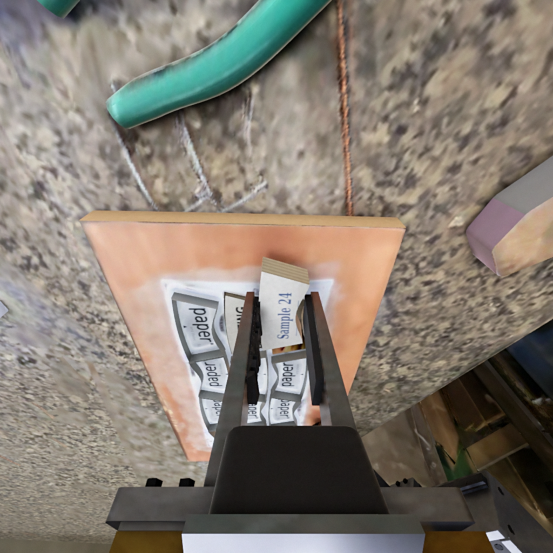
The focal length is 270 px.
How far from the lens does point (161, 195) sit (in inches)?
5.17

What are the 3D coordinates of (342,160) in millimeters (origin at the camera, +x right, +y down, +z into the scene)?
(30, -53, 123)

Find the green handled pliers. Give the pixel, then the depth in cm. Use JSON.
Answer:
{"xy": [247, 42], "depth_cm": 8.6}

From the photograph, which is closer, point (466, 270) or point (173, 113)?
point (173, 113)

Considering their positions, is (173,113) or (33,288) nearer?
(173,113)

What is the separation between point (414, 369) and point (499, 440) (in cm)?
113.7

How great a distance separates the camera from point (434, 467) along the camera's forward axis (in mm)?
1033

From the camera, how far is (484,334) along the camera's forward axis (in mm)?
196

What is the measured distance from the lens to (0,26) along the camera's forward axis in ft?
0.31

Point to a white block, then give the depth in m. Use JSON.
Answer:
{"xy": [288, 287], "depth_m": 0.121}

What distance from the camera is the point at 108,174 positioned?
0.12 metres

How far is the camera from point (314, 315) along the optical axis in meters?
0.12

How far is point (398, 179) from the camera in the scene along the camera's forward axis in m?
0.13

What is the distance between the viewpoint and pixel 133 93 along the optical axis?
0.09m

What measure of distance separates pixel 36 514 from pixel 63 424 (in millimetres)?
390

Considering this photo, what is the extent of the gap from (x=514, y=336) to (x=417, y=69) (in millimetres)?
198

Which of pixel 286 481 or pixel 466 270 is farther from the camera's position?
pixel 466 270

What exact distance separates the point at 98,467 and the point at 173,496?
396mm

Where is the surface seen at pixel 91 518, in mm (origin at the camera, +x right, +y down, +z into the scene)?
(-336, 439, 485)
